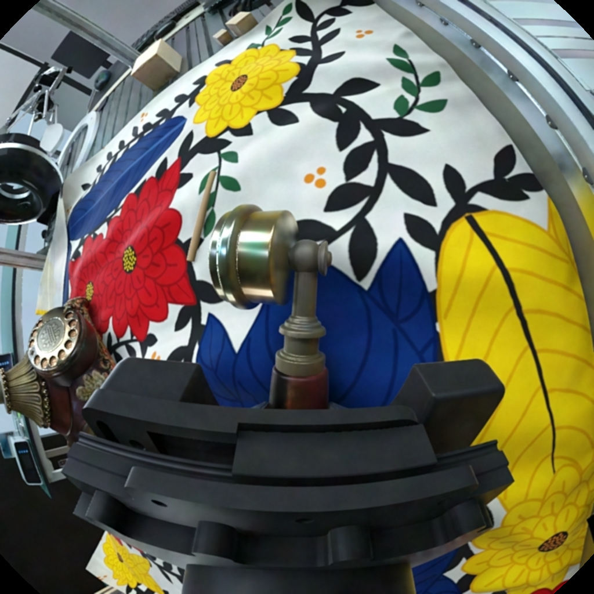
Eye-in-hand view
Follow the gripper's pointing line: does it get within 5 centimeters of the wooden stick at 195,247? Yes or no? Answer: No
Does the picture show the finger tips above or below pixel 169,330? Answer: Below
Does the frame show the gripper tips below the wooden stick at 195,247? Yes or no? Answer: Yes
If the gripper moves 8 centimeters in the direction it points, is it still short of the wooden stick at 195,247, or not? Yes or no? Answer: Yes
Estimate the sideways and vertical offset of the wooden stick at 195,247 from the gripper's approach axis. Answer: Left by 9.2 centimeters, up by 6.4 centimeters
